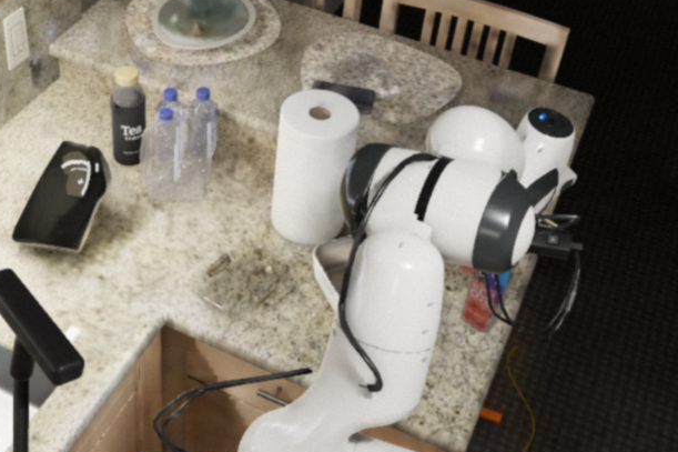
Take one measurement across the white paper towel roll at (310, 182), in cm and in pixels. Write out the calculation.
True size: about 31.2 cm
Edge pixels: (303, 244), (323, 89)
Apparent size = sqrt((323 - 303)^2 + (244 - 89)^2) = 156 px
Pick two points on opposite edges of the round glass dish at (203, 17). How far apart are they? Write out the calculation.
True size: about 24.8 cm
Edge pixels: (152, 17), (256, 17)
Apparent size = 256 - 152 = 104 px
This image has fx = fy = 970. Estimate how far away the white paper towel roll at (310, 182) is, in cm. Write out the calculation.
Distance from the camera = focal length * true size / apparent size = 970 * 31.2 / 156 = 194.0 cm
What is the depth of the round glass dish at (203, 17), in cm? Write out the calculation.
Distance from the camera = focal length * true size / apparent size = 970 * 24.8 / 104 = 231.3 cm
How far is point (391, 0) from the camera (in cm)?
234.6
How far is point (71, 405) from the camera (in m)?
1.612
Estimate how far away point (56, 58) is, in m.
2.276
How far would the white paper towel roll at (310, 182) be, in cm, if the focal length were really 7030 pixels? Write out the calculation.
Distance from the camera = focal length * true size / apparent size = 7030 * 31.2 / 156 = 1406.0 cm
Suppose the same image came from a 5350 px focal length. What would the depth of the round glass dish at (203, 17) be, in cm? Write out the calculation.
Distance from the camera = focal length * true size / apparent size = 5350 * 24.8 / 104 = 1275.8 cm
